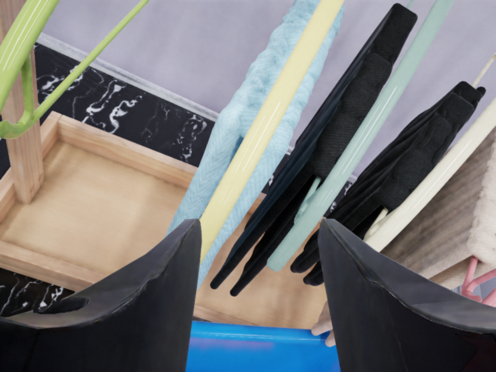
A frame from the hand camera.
Operator check: the yellow hanger @ (288, 74) left or right of TCP? right
How far are the tips of the gripper jaws from the pale green hanger @ (387, 101), in inches? 5.7 inches
Q: lateral offset of the cream hanger @ (394, 226) from the end effector's fingertips. Answer in inches. right 3.5 inches
how far forward along the tool axis is the cream hanger @ (394, 226) relative to the finger tips
Answer in inches. 2.4 inches
How far apart sideways are the gripper tips and the lime green hanger @ (20, 51), and in what direction, in inches? left 4.2 inches
